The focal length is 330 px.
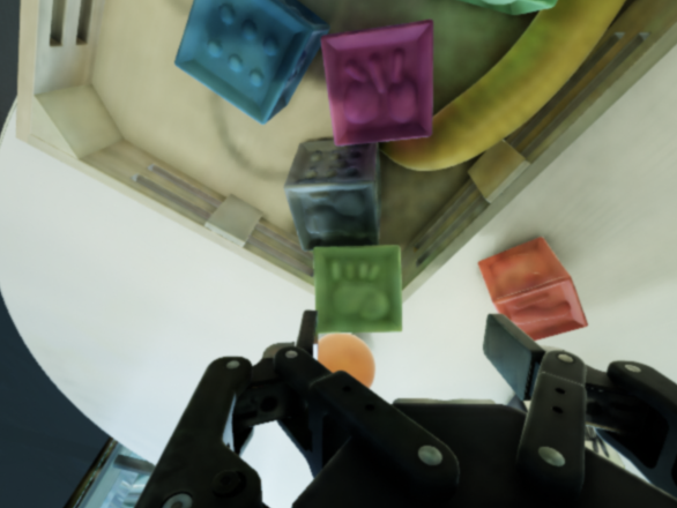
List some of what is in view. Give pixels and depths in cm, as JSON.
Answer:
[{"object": "blue block", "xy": [253, 37], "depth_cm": 16.9}, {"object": "red block", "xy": [552, 299], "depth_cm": 24.8}, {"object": "green block", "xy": [366, 274], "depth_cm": 20.7}, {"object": "magenta block", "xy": [397, 72], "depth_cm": 17.1}]

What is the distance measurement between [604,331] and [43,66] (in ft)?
1.600

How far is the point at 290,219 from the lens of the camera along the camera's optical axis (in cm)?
28.3

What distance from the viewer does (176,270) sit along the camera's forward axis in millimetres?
334

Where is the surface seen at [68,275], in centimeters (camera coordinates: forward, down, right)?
(35.1, 2.3, -28.4)

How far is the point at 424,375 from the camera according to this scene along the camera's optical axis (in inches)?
15.32

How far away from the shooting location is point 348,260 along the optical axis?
0.686 ft

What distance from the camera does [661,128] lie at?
8.88 inches

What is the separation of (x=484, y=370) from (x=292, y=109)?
0.335 metres

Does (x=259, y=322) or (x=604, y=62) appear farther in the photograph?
(x=259, y=322)

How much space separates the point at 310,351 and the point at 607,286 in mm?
306

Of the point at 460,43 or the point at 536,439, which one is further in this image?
the point at 460,43

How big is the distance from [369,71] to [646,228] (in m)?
0.256

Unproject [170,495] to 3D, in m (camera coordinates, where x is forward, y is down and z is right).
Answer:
(0.064, 0.047, -0.033)

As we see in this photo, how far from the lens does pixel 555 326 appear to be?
261mm

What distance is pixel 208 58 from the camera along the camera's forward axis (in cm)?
17.7

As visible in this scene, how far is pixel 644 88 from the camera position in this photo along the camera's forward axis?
0.702 ft

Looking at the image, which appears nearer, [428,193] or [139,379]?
[428,193]
